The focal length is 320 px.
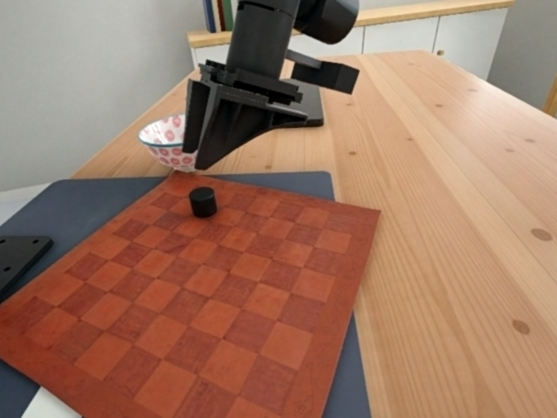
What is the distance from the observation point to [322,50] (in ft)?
4.961

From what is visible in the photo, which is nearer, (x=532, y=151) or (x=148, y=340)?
(x=148, y=340)

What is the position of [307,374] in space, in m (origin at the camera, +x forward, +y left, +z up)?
(0.205, -0.018, -0.106)

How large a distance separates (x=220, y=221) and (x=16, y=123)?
196.8 centimetres

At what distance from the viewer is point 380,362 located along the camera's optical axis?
0.214m

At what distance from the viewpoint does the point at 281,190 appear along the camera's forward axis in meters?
0.394

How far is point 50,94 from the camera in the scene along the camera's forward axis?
164.9 cm

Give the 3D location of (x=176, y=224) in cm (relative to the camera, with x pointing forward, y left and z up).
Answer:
(34.5, 11.3, -1.7)

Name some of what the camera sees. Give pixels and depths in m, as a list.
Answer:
- black cylinder (200,203): 0.338 m
- reddish-brown checkerboard (280,321): 0.238 m

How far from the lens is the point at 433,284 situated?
0.265 metres

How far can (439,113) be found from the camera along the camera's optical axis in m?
0.575

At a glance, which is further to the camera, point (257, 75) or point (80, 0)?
point (80, 0)

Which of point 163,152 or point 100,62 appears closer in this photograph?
point 163,152

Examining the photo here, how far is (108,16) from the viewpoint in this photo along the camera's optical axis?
1.547 metres

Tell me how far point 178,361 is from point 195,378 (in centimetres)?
1.8

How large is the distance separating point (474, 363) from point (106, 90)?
2000mm

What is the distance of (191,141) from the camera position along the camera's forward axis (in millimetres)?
355

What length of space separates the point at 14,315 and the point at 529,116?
730mm
